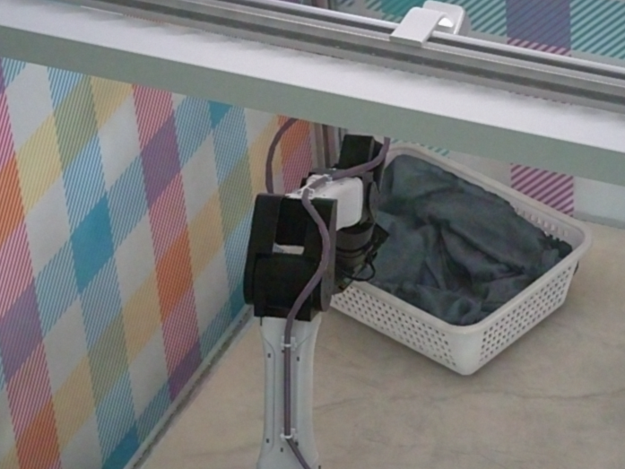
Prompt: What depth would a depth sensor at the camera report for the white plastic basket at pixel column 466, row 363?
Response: 4.28 metres.

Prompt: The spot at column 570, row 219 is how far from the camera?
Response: The camera is 4.36 metres from the spot at column 570, row 219.

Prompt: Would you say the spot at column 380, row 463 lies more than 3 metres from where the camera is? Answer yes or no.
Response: yes

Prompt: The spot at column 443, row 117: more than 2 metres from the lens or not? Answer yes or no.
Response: yes

